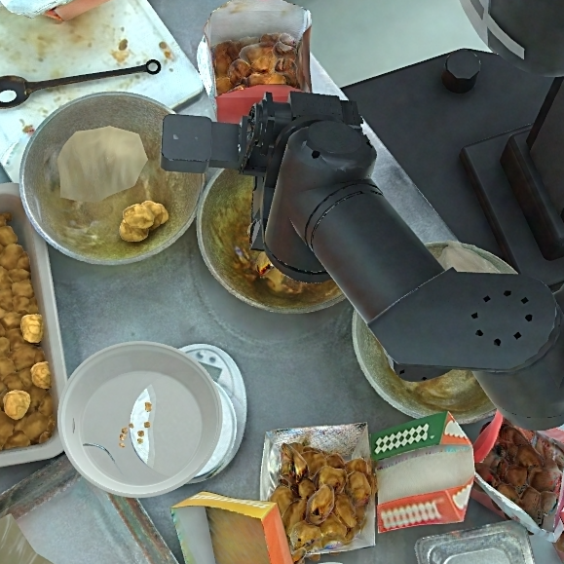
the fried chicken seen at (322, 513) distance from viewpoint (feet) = 5
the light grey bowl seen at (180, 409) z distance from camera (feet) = 5
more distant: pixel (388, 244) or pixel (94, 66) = pixel (94, 66)
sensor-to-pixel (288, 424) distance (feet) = 5
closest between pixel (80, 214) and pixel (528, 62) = pixel (528, 62)
